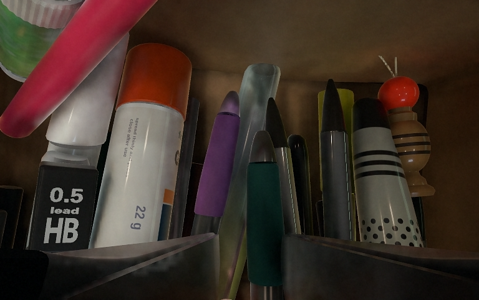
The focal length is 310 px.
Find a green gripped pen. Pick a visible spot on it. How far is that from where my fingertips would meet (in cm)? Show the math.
Where the fingertips would meet: pixel (250, 247), depth ≈ 8.7 cm
Green gripped pen: pixel (262, 288), depth ≈ 8.7 cm
Ahead = object depth - fingertip depth = 8.7 - 8.7 = 0.0 cm
Right of the fingertips ≈ 0.3 cm
Down from the fingertips ≈ 1.1 cm
Distance = √(ahead² + right² + down²) = √(0.0² + 0.3² + 1.1²) = 1.1 cm
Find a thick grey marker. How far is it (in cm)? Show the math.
Location: (385, 197)
Edges: (354, 182), (403, 170)
Apparent size = √((403 - 354)² + (182 - 170)²) = 50 px
Real size ≈ 1.5 cm
Distance = focal length · real size / apparent size = 310 · 1.5 / 50 = 9.3 cm
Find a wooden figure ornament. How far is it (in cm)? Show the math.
Location: (408, 141)
Edges: (398, 152), (430, 142)
Apparent size = √((430 - 398)² + (152 - 142)²) = 34 px
Real size ≈ 1.1 cm
Distance = focal length · real size / apparent size = 310 · 1.1 / 34 = 10.0 cm
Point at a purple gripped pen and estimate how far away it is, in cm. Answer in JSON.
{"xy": [222, 155], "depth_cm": 10.2}
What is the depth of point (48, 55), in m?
0.072
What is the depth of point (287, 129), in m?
0.138
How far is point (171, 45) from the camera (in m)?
0.120
